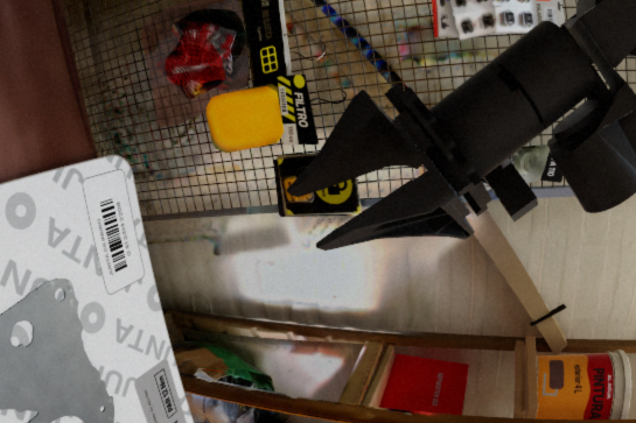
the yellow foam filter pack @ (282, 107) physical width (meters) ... 0.126
